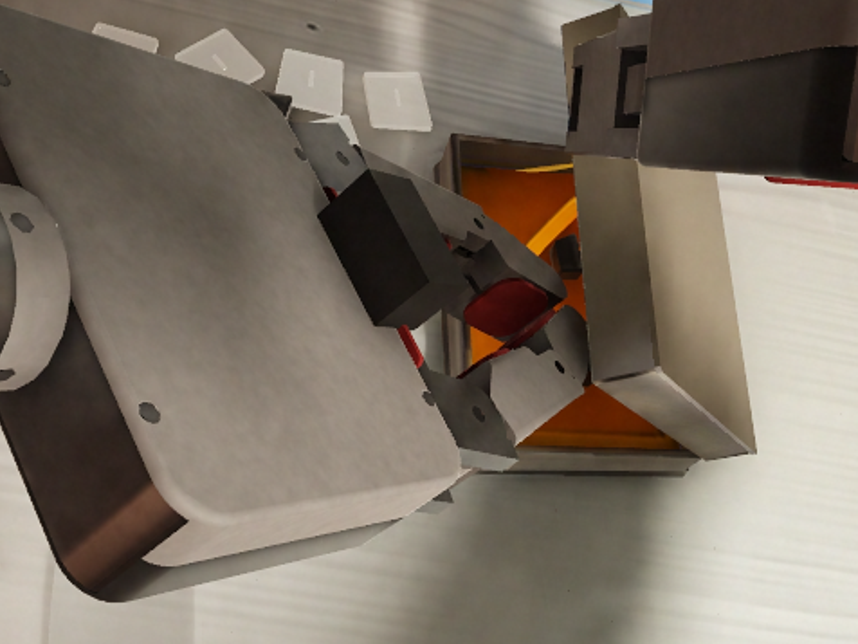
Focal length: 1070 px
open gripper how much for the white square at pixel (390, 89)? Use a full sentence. Edge to edge, the white square at pixel (390, 89) spans 1.3 inches.
